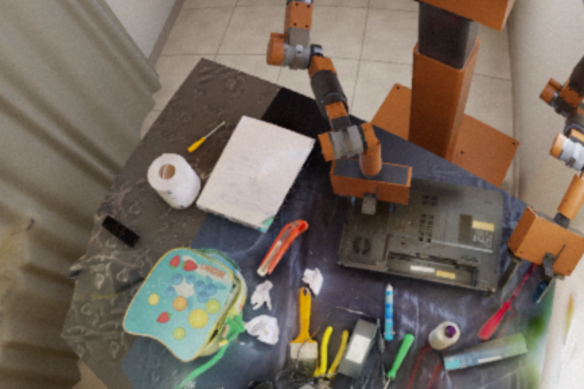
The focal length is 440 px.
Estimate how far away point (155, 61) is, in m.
2.403
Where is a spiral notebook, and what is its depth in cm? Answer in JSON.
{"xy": [277, 159], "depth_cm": 110.9}
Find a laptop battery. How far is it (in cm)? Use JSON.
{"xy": [493, 349], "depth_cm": 83.3}
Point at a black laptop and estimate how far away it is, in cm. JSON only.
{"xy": [462, 255], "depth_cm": 89.0}
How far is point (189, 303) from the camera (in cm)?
95.0
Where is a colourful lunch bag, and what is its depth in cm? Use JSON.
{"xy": [185, 296], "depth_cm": 95.7}
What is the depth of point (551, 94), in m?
0.806
